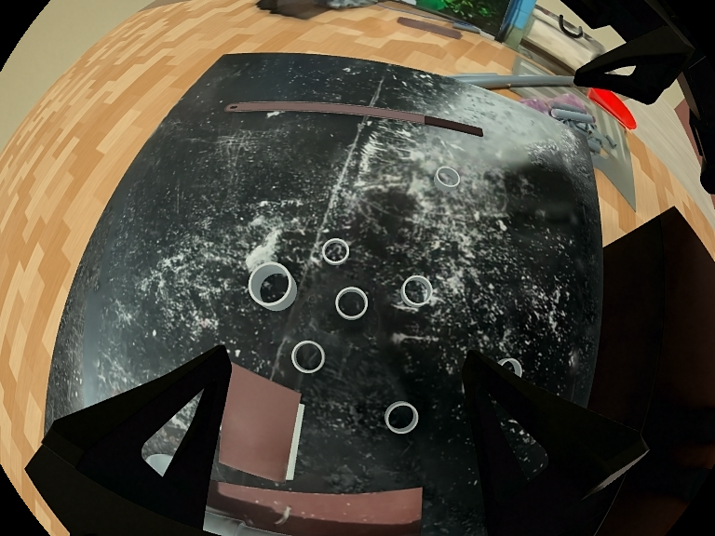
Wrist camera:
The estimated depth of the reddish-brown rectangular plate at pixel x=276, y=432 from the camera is 152 mm.
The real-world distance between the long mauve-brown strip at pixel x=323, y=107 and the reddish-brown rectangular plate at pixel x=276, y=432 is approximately 271 mm.
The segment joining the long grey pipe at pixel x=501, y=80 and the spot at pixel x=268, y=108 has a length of 678 mm.
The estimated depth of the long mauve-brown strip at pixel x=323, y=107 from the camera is 236 mm.
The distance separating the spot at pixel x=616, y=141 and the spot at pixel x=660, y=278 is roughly 803 mm.
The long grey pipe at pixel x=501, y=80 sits 570 mm from the camera.
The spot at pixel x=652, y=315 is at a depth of 170 mm.
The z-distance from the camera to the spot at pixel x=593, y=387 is 215 mm.
